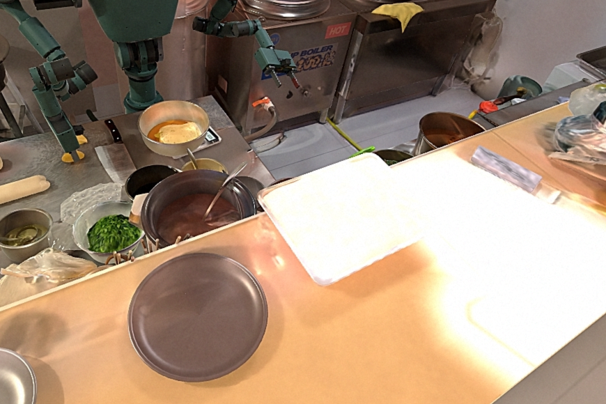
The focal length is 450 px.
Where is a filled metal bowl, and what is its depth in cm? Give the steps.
Position in the image: (181, 123)
Endpoints: (138, 128), (208, 128)
Apparent size = 208 - 138 = 70 px
Actual size: about 22.0 cm
Distance from the camera = focal length * actual size / apparent size = 450 * 22.0 / 70 = 141.4 cm
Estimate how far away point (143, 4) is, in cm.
149.5
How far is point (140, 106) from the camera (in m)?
1.787
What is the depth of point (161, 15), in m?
1.558
